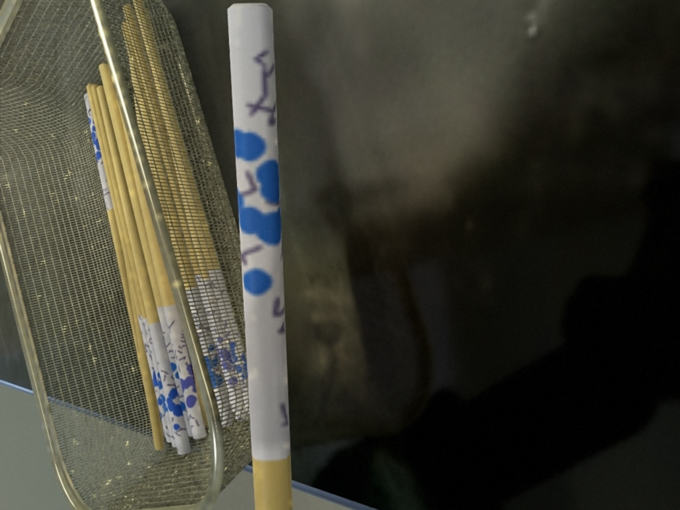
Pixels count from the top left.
Input: What's the distance to the chopstick at (271, 346) from the camera position? Answer in centimeters.
Output: 11.9
Input: What's the distance to the surface at (201, 495) from the camera position? Answer in centimeters.
Output: 32.6
Input: What's the distance to the metal mesh basket at (179, 483) from the camera position? Answer in centimeters.
Output: 36.5
